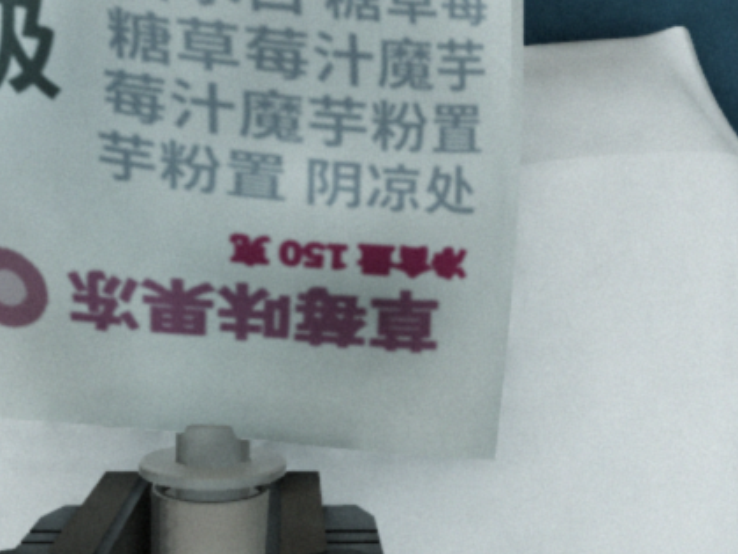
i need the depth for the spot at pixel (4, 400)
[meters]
~0.14 m

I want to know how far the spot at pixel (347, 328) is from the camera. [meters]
~0.14 m

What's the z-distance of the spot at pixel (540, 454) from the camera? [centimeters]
~19 cm

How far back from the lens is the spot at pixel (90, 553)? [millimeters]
~116 mm

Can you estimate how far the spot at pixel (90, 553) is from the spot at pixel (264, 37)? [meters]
~0.06 m

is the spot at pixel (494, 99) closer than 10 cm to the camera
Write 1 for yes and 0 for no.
0

